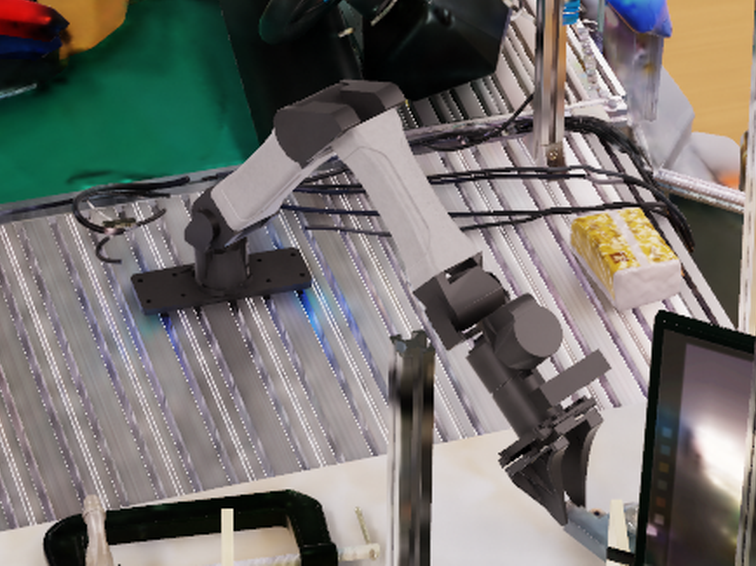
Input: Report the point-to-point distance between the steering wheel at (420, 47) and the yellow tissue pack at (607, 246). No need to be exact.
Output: roughly 48cm
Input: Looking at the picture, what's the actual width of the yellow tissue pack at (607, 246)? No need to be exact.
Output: 9cm
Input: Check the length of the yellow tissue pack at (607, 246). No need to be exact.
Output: It measures roughly 13cm.
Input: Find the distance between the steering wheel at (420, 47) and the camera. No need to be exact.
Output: Around 460cm.
